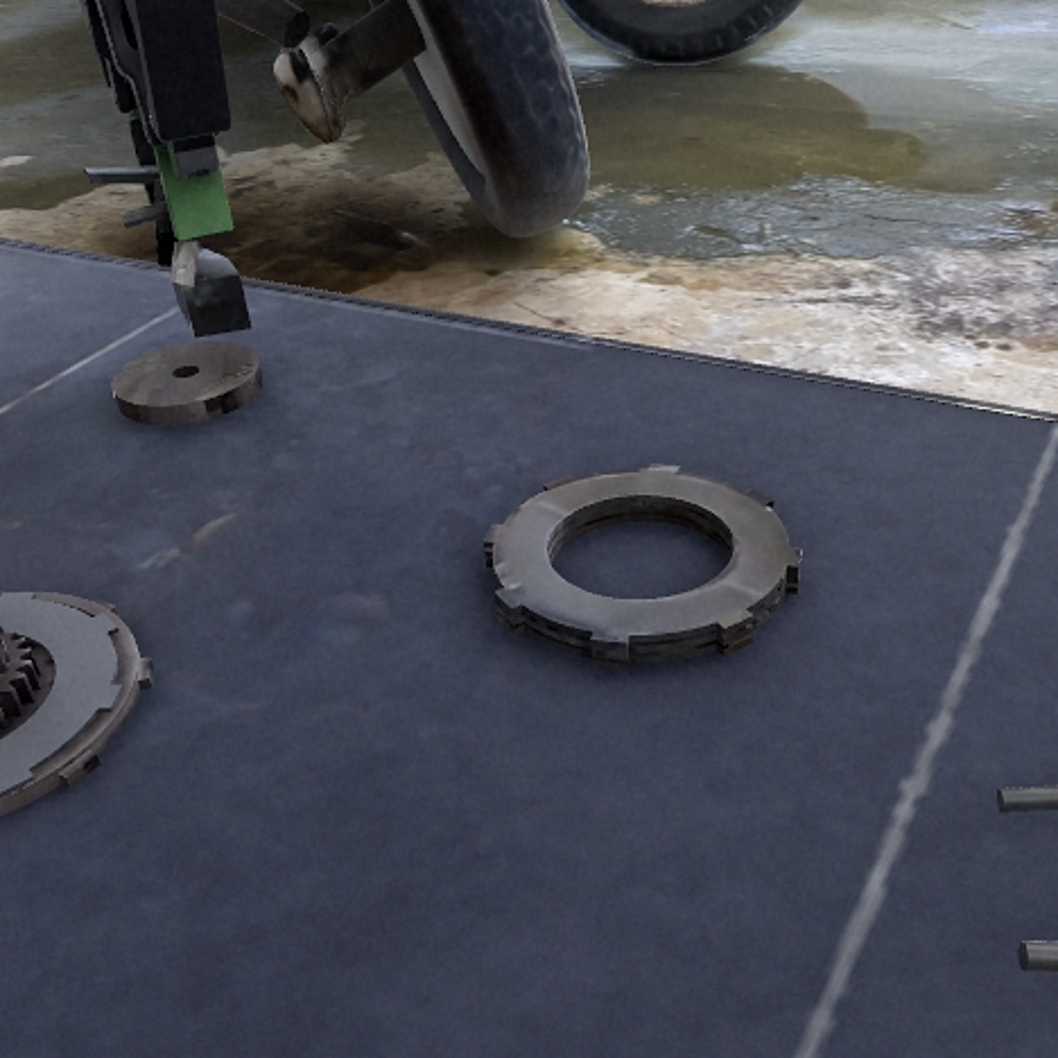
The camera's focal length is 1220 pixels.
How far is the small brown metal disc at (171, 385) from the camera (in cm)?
51.9
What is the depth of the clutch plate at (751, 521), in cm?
40.4
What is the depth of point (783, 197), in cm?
118.9
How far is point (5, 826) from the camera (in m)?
0.338
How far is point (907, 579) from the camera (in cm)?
40.0
